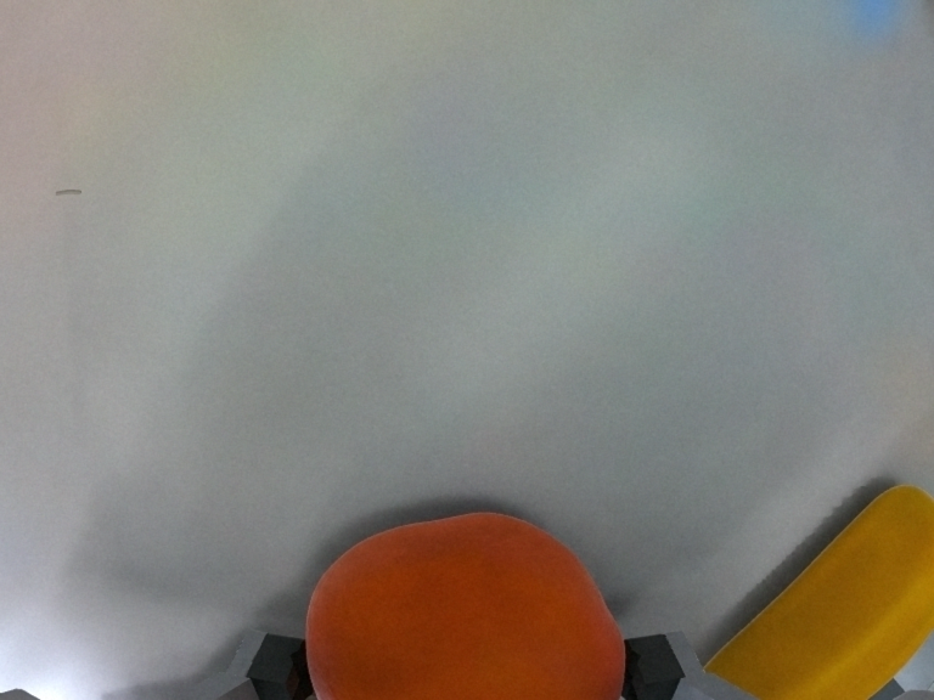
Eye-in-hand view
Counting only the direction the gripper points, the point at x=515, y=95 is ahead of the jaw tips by 18 mm.
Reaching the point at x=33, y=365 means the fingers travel 131 mm left, 69 mm up and 17 mm forward.
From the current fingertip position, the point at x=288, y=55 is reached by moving 40 mm left, 141 mm up and 17 mm forward.
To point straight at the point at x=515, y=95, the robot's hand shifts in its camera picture up.
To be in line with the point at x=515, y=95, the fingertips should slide 11 mm right.
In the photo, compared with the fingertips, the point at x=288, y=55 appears higher.
